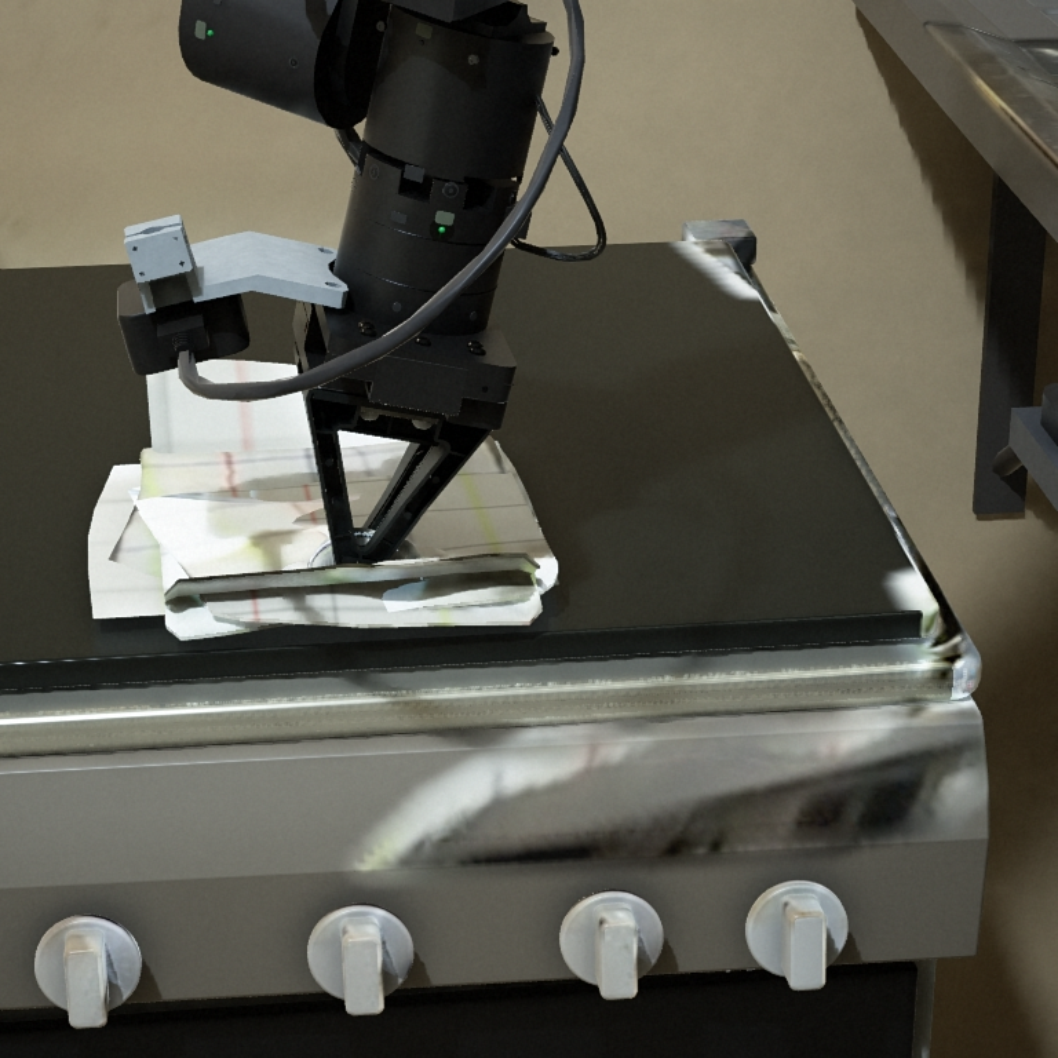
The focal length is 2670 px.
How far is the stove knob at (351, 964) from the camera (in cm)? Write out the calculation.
Actual size ≈ 3.8 cm
Endpoints: (326, 991), (397, 916)
Apparent size = sqrt((397 - 326)^2 + (991 - 916)^2) = 103 px
Distance = focal length * actual size / apparent size = 2670 * 3.8 / 103 = 98.5 cm
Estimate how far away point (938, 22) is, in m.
1.268
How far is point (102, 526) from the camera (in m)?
1.032
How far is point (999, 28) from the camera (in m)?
1.286
